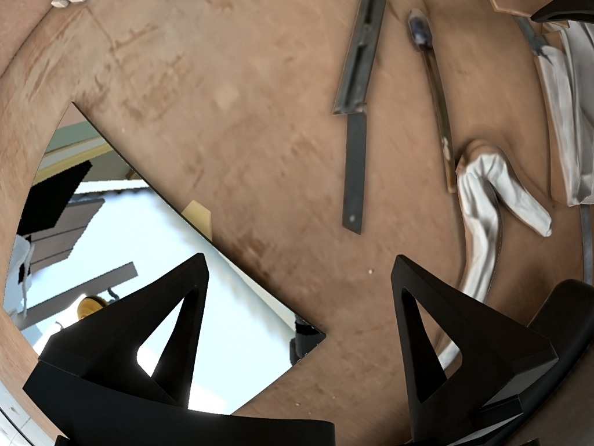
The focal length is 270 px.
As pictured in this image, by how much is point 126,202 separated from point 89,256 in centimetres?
7.7

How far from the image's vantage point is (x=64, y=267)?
219mm

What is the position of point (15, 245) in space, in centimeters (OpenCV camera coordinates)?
(-35.8, 2.8, 21.5)

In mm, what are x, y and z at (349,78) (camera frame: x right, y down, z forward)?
(41, -112, 189)

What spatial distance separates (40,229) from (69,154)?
3.93 inches

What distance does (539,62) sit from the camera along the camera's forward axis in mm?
178

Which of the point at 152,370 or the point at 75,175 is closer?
the point at 75,175

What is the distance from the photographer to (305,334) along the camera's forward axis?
0.745ft

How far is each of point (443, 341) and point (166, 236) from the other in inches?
10.70

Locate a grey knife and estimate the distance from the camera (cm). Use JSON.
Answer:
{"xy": [365, 28], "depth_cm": 18.2}

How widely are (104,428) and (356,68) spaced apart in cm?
23.8

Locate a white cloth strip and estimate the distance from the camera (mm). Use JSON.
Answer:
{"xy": [484, 156], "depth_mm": 187}

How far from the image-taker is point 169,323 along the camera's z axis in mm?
226

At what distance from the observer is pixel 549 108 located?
18.8 centimetres

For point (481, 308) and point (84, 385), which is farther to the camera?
point (481, 308)

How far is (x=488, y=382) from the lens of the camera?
1.83 inches

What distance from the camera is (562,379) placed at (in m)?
0.124

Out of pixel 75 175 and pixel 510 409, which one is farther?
pixel 75 175

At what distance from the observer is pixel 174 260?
8.52 inches

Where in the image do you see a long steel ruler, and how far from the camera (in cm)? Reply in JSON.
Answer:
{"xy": [588, 243], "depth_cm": 21.9}
